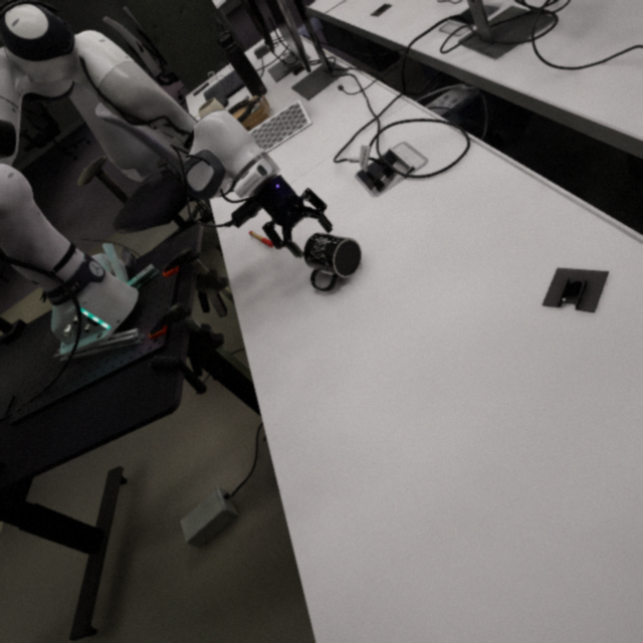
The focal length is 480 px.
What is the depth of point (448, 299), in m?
0.849
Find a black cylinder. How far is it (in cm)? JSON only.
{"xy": [240, 57], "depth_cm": 197.3}
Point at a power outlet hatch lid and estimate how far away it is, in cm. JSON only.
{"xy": [407, 157], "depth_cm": 120.2}
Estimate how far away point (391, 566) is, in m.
0.619
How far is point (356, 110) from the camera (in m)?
1.528
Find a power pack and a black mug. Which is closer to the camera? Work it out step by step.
Power pack: at (218, 511), depth ≈ 166.6 cm
Black mug: at (342, 263), depth ≈ 99.5 cm
Compare the depths: 99.5 < 166.6
Answer: black mug
